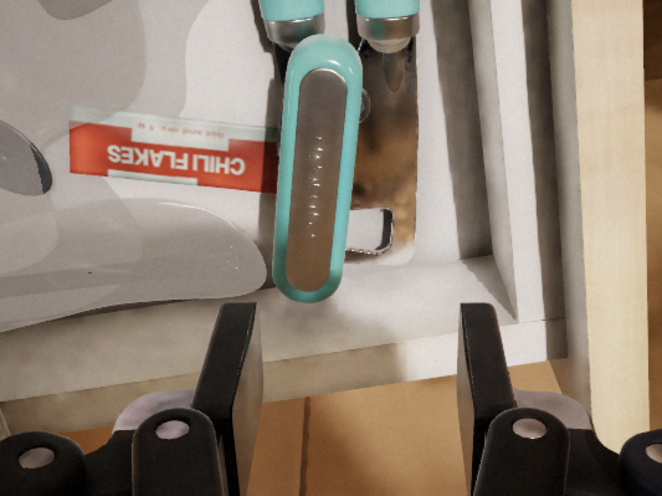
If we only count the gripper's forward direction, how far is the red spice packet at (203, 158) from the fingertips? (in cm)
Approximately 15.3 cm.
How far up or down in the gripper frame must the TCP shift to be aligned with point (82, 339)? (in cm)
It's 8.3 cm down in the gripper's frame.
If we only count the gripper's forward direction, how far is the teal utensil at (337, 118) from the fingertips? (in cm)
Approximately 11.4 cm.
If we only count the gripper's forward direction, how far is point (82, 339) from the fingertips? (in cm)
Approximately 13.6 cm.
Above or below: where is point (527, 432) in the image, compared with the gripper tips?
In the image, point (527, 432) is below the gripper tips.
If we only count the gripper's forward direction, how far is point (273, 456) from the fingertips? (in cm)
Approximately 23.6 cm.
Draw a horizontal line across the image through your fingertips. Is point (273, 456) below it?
Yes.
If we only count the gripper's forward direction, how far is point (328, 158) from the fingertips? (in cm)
Approximately 11.3 cm.
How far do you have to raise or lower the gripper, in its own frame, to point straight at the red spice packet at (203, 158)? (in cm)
Move 1.8 cm down.
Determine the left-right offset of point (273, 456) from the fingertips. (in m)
That's 0.055 m left.
